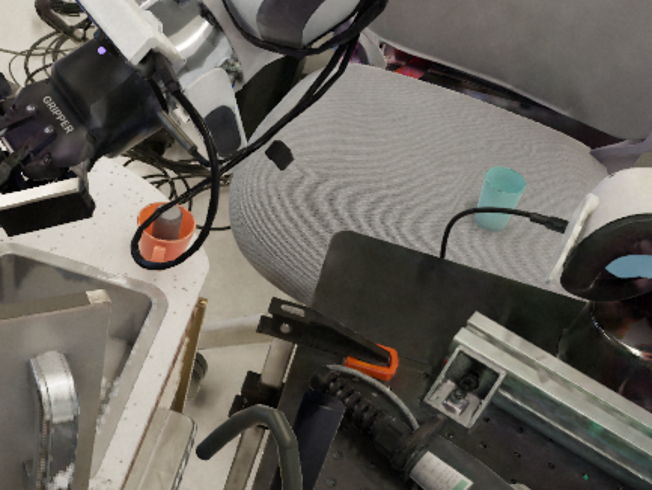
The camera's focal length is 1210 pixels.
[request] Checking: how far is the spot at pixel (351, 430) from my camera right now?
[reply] about 35 inches
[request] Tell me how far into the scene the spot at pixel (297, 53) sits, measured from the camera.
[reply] about 30 inches
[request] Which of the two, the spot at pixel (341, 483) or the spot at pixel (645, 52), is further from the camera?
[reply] the spot at pixel (645, 52)
